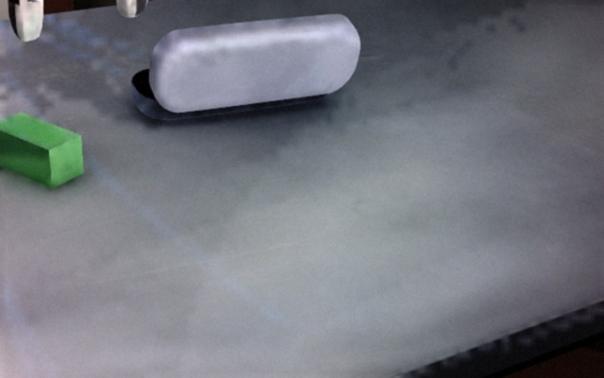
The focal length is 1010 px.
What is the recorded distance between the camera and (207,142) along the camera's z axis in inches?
29.22

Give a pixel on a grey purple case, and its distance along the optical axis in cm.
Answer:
(178,71), 71.0 cm

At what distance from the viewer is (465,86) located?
2.817 feet

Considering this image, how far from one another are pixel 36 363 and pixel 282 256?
165 mm

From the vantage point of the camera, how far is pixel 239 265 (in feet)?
1.97

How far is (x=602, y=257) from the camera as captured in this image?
62.7 cm

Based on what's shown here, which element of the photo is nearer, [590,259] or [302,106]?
[590,259]

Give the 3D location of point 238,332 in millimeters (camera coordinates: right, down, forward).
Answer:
(-34, 77, 543)

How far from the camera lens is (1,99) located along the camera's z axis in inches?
31.14

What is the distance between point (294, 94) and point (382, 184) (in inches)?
4.61

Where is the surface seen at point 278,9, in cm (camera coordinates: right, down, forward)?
(-2.3, -18.0, 101.1)

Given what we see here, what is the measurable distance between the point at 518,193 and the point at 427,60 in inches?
9.64

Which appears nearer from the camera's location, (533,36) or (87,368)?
(87,368)

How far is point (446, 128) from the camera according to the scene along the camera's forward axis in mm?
782

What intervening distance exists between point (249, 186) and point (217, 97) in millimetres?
90

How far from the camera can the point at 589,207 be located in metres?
0.68

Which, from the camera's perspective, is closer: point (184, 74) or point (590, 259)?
point (590, 259)

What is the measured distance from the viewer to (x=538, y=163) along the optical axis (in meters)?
0.74

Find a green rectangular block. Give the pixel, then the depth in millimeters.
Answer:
(54,145), 662 millimeters
